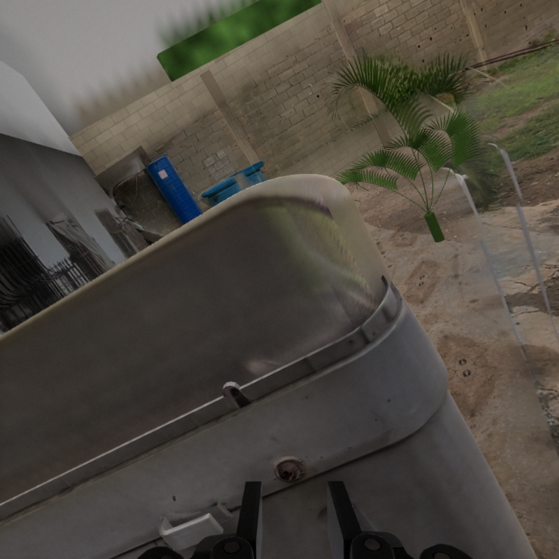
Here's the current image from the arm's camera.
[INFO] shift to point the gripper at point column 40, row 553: 12.5 cm left; 4.3 cm down
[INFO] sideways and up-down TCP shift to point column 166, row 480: 5.7 cm left; 0.4 cm up
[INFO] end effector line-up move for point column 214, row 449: 3.4 cm left; 2.0 cm up
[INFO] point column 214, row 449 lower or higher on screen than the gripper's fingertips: higher
